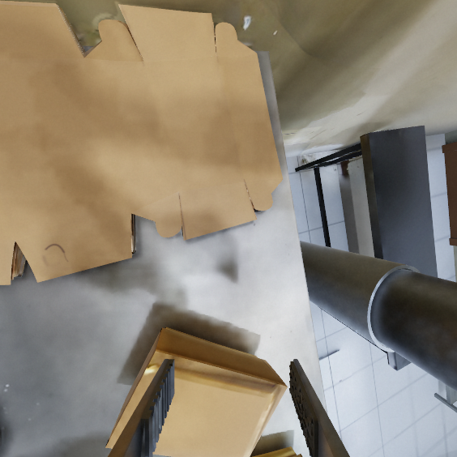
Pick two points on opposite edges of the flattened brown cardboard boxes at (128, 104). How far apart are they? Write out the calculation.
Actual size ≈ 23.5 cm
Edge pixels: (128, 5), (128, 258)
Size in the image = 258 − 5 = 253 px
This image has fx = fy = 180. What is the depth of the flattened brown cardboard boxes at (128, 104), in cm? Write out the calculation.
Depth = focal length × actual size / size in the image = 180 × 23.5 / 253 = 16.7 cm
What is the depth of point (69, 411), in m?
0.19
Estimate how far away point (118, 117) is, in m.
0.17
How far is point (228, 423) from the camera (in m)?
0.18
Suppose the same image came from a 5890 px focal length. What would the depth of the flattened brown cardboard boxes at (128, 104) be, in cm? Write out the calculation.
Depth = focal length × actual size / size in the image = 5890 × 23.5 / 253 = 547.1 cm
